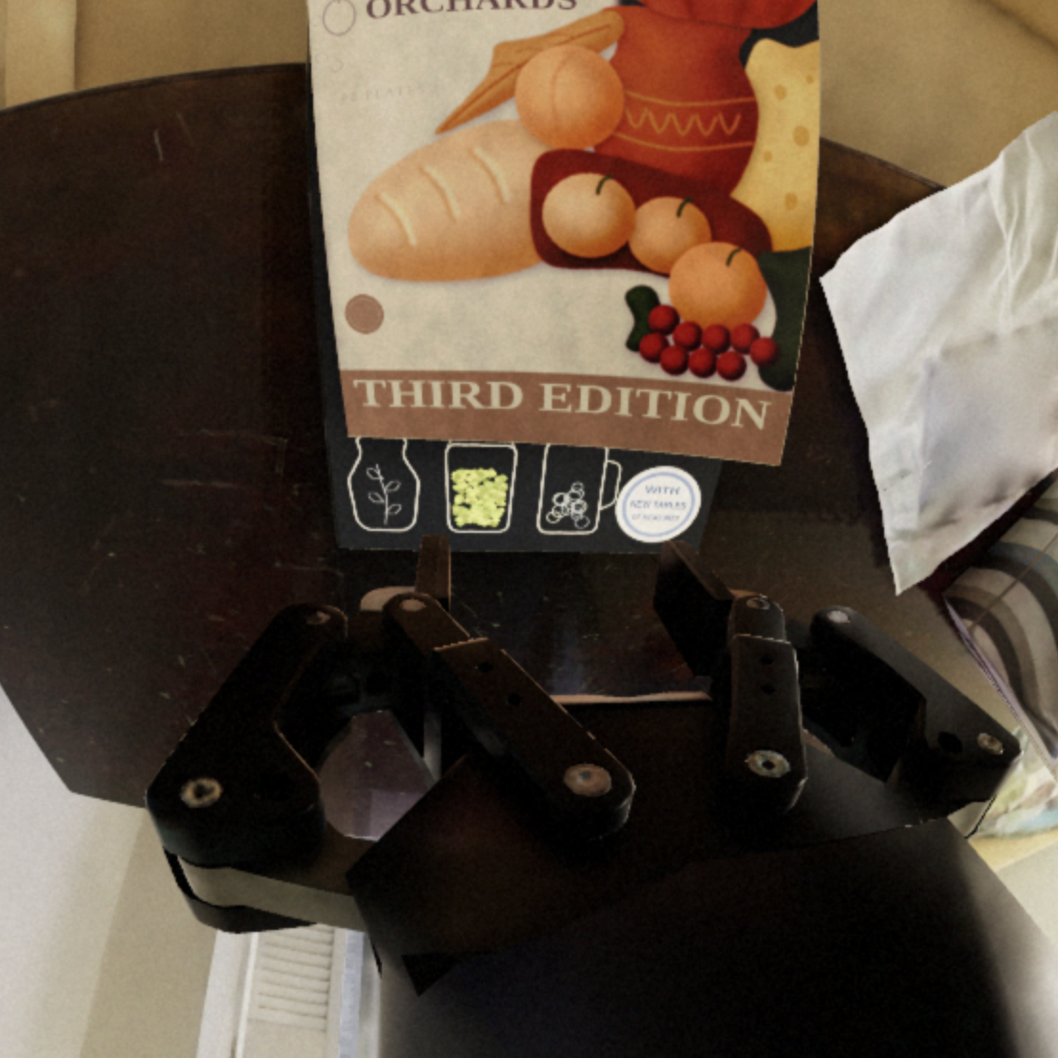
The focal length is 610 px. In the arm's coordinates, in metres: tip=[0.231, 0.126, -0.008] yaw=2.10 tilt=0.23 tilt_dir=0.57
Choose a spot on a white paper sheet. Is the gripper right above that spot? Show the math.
White paper sheet: at (1015, 329)
Spot straight below the gripper: (530, 464)
Offset right in the picture ≈ 0.248 m
Offset up in the picture ≈ 0.080 m
Picture right, in the arm's axes = (cos(yaw), sin(yaw)) = (cos(2.10), sin(2.10)) = (-0.505, 0.863)
Picture up, in the arm's axes = (-sin(yaw), cos(yaw)) = (-0.863, -0.505)
Move = offset right × picture right + offset up × picture up = 0.248 × (-0.505, 0.863) + 0.080 × (-0.863, -0.505) = (-0.194, 0.174) m
Goal = tip + move = (0.231, 0.126) + (-0.194, 0.174) = (0.037, 0.300) m
Distance to move = √((-0.194)² + 0.174²) = 0.261 m
Lined up (within 0.02 m)? 0.261 ≥ 0.02, so no
